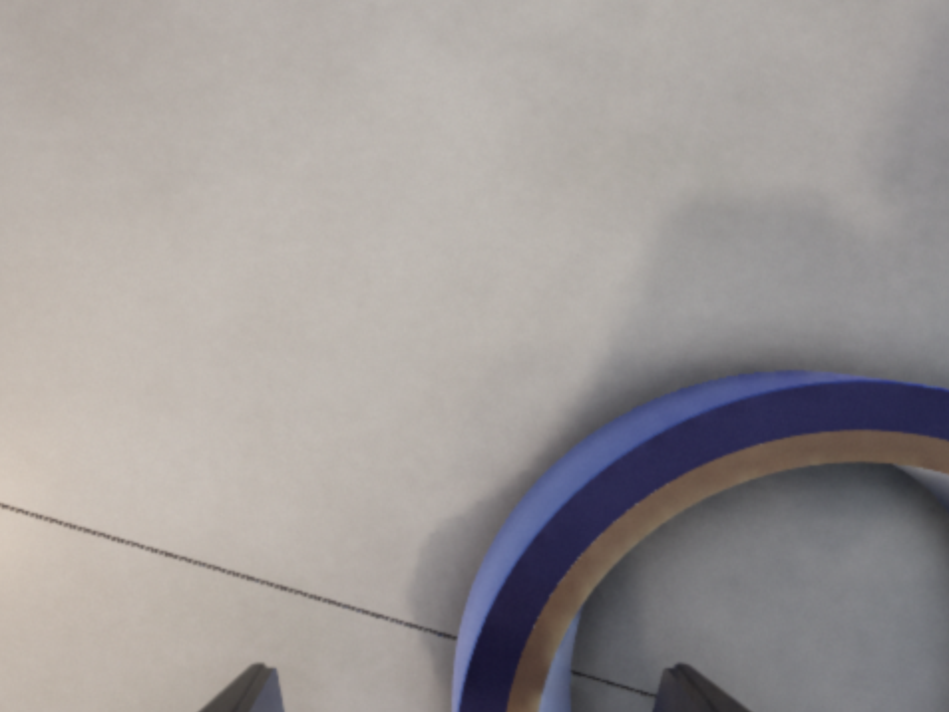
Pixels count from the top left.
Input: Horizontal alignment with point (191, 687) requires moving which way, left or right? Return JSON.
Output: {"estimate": "left"}
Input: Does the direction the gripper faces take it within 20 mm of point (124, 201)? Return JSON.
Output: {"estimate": false}
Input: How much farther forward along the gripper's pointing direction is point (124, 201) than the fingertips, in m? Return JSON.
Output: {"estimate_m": 0.065}
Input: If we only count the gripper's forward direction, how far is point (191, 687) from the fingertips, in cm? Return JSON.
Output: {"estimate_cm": 1.9}
